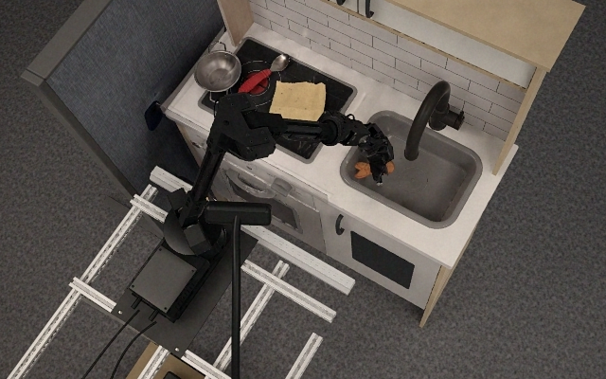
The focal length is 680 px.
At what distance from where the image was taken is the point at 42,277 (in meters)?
1.980

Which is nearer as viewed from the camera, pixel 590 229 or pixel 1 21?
pixel 590 229

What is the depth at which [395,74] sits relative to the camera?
1.338 m

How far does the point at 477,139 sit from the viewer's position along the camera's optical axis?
1329 millimetres

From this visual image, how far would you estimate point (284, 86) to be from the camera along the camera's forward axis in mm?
1398

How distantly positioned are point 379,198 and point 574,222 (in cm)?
87.2

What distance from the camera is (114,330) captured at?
1902 millimetres

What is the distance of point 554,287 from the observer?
1.843 metres

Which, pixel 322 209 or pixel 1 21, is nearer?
pixel 322 209

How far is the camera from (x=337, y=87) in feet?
4.576

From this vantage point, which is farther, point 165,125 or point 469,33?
point 165,125

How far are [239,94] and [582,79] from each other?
56.92 inches

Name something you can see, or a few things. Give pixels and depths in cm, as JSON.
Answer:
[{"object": "silver metal wok", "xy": [210, 66], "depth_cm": 143.3}, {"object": "spoon", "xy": [276, 66], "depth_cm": 142.4}]

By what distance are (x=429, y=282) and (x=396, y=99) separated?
15.36 inches

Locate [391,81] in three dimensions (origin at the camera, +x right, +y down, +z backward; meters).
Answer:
(0.178, -0.217, -1.371)

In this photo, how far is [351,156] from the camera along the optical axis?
4.372 ft

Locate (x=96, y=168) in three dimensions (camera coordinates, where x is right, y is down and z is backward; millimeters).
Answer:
(-639, -66, -2100)

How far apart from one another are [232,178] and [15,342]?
89.3 centimetres
